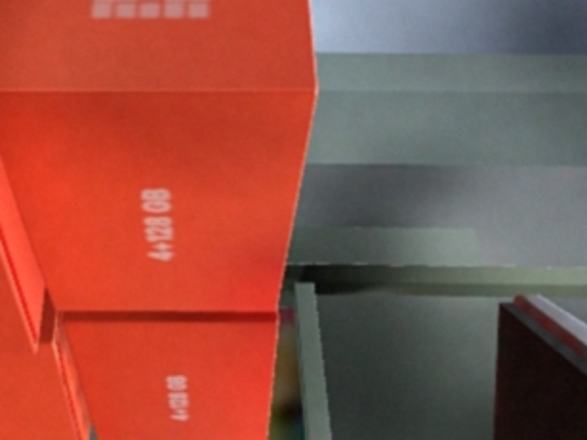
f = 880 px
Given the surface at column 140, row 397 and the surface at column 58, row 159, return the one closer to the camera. the surface at column 58, row 159
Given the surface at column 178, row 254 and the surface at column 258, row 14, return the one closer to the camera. the surface at column 258, row 14
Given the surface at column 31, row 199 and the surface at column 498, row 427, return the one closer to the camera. the surface at column 498, row 427
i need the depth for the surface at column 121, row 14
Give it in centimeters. roughly 14 cm
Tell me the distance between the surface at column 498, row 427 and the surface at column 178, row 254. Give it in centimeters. roughly 8 cm
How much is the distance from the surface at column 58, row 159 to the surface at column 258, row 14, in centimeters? roughly 4 cm
